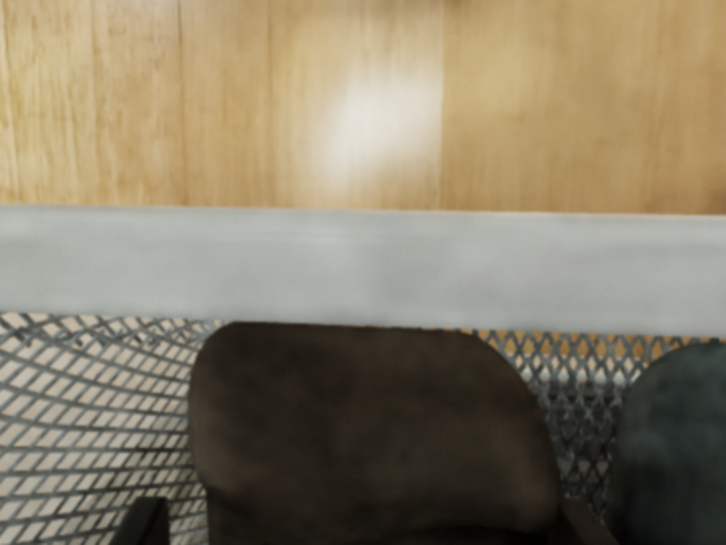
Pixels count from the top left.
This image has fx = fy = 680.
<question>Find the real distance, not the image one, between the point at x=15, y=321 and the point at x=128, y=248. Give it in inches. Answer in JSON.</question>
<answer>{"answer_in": 32.8}</answer>
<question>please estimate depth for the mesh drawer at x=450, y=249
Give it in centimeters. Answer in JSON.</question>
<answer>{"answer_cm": 6.4}</answer>
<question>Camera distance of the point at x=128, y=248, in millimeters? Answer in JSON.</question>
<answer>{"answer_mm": 66}</answer>
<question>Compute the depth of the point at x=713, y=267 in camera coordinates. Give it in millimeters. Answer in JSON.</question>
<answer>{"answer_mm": 63}</answer>
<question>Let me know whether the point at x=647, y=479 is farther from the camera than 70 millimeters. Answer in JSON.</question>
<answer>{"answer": true}</answer>
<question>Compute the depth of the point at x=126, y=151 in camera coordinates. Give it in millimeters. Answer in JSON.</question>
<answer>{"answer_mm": 1024}</answer>
